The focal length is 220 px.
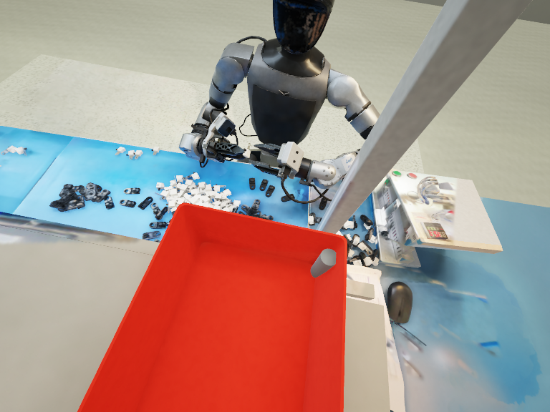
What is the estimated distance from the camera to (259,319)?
0.317 metres

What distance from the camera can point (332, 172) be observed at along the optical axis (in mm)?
482

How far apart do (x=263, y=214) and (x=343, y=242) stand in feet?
1.214

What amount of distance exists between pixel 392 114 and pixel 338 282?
197 millimetres

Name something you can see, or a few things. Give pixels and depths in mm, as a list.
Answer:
- dark computer mouse [404,303]: 526 mm
- grey post [442,65]: 178 mm
- white machine [399,211]: 564 mm

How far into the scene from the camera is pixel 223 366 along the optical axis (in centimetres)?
28.6

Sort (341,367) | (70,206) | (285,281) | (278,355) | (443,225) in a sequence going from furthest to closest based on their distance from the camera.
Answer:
(70,206)
(443,225)
(285,281)
(278,355)
(341,367)

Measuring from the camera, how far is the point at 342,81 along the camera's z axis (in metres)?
0.522

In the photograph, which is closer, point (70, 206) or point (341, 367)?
point (341, 367)

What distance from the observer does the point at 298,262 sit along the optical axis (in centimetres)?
36.4

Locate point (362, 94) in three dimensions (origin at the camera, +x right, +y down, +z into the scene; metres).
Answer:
(0.210, -0.270, 0.530)

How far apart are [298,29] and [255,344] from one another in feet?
1.795

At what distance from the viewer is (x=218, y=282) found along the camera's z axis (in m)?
0.337

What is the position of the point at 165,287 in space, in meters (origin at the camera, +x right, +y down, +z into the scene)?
(-0.140, 0.104, 0.280)

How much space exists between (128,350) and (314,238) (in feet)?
0.795

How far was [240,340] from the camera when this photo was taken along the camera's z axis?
30.2cm

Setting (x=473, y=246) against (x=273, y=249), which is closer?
(x=273, y=249)

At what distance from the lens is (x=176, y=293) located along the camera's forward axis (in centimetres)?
31.0
